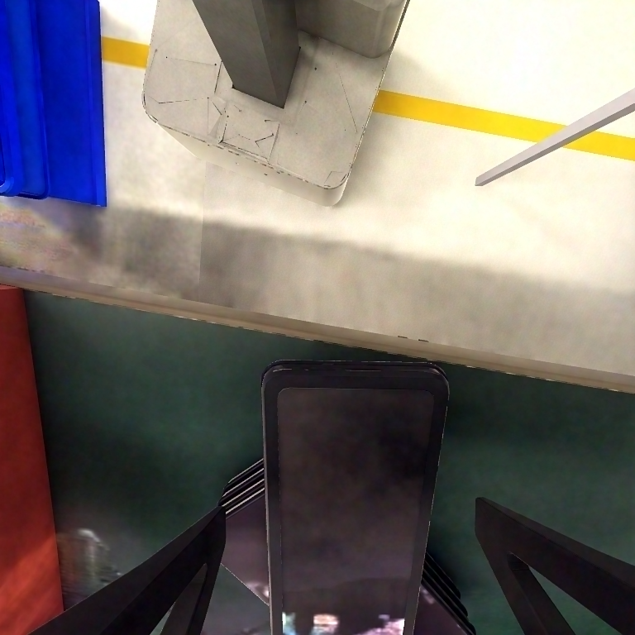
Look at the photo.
How much should the end effector move right or left, up or down, and forward or back to get to the phone at (374,449)?
Answer:
0.4 inches right; 0.7 inches up; 0.5 inches forward.
How much should the end effector move right or left, up or down, and forward or back to get to the point at (50,335)?
A) 6.3 inches left; 2.4 inches down; 2.0 inches forward
B) 6.3 inches right; 2.4 inches down; 2.0 inches forward
C) 6.3 inches right; 2.4 inches up; 2.0 inches forward
D) 6.3 inches left; 2.4 inches up; 2.0 inches forward
Answer:
D
My fingers vs the point at (51,494): how far apart, left to right?
A) 7.3 inches left
B) 7.3 inches right
Answer:
A
What's the camera depth reading for the point at (627,436)?
A) 15.8 inches
B) 9.5 inches
C) 5.7 inches
D) 3.4 inches
Answer:
C
Determine if the end effector, advanced 2 inches along its pointing direction, would still be short of the point at (51,494).
A) Yes
B) No
Answer:
A
How far does the point at (627,436) sit to either side of the jaws?
A) 6.8 inches right
B) 6.8 inches left
Answer:
A
